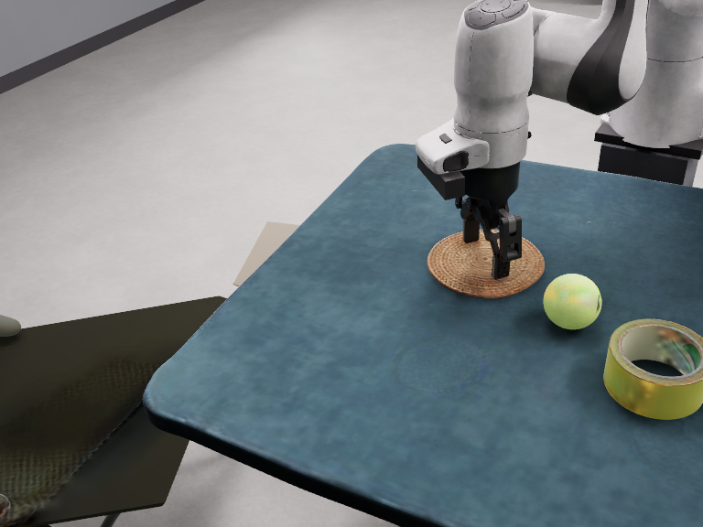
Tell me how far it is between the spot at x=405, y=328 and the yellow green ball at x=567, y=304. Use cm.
Approx. 19.3 cm
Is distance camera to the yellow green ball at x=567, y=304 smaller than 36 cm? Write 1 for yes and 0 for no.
0
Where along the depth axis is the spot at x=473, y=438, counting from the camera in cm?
Approx. 71.1 cm
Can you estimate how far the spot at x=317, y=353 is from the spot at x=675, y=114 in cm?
Approx. 72.2 cm
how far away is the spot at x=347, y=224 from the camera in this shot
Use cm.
Approx. 105.7 cm
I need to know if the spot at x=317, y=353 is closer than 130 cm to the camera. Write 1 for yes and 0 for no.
1
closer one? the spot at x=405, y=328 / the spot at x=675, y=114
The spot at x=405, y=328
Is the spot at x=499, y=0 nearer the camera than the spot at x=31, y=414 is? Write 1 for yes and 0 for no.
1
